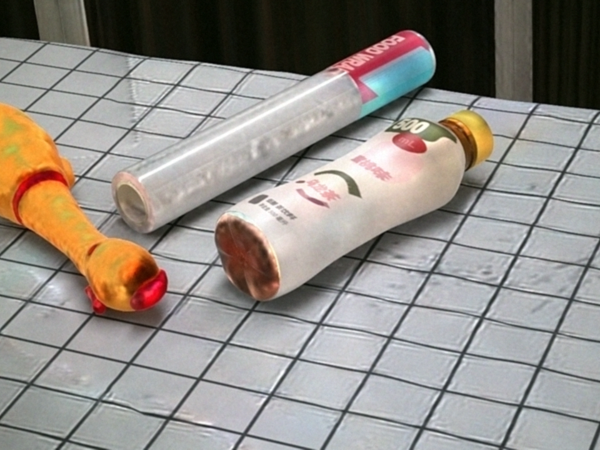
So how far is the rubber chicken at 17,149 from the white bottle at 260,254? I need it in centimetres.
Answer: 20.9 centimetres
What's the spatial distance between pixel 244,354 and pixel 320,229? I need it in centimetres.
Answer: 9.5 centimetres
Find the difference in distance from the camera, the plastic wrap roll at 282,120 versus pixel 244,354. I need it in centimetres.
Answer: 17.3 centimetres
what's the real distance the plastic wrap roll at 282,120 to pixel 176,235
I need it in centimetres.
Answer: 12.3 centimetres
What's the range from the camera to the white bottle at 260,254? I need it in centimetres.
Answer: 98.3 centimetres
